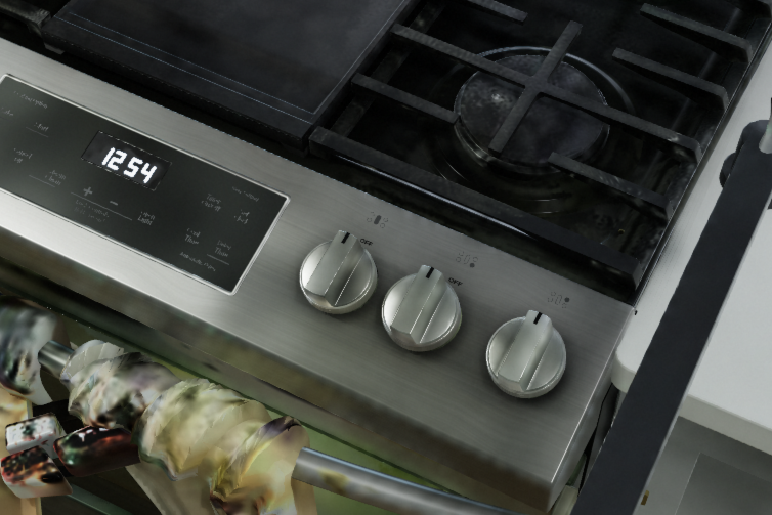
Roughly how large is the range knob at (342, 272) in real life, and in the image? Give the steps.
Physical size ≈ 5.1 cm
Endpoints: (307, 298), (369, 254)
Size in pixels = √((369 - 307)² + (298 - 254)²) = 76 px
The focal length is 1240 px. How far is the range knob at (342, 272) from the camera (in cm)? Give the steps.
Depth = focal length · physical size / size in pixels = 1240 · 5.1 / 76 = 83.2 cm
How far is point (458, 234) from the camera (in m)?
0.872
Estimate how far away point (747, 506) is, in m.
0.975
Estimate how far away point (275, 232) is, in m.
0.880
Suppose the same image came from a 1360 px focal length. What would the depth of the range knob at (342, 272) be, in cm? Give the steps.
Depth = focal length · physical size / size in pixels = 1360 · 5.1 / 76 = 91.3 cm
